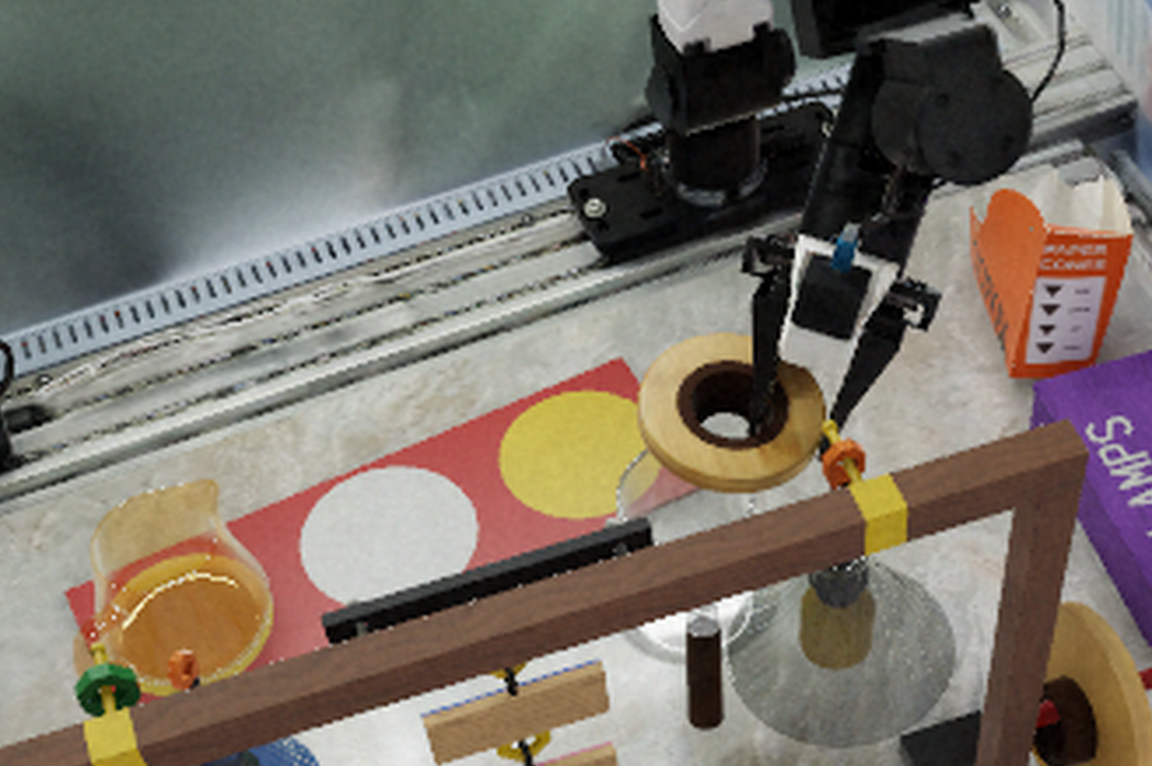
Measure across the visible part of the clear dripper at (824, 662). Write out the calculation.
Actual span ≈ 11.0 cm
Opposite edges: (735, 691), (951, 623)
Span in the image = √((951 − 735)² + (691 − 623)²) = 226 px
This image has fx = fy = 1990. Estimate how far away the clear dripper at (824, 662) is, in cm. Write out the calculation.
Distance from the camera = focal length × actual span / span in the image = 1990 × 11.0 / 226 = 96.9 cm
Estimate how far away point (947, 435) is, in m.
1.27
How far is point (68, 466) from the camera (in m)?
1.31
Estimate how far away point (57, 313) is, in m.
1.38
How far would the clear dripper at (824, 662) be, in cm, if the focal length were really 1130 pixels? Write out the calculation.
Distance from the camera = focal length × actual span / span in the image = 1130 × 11.0 / 226 = 55.0 cm
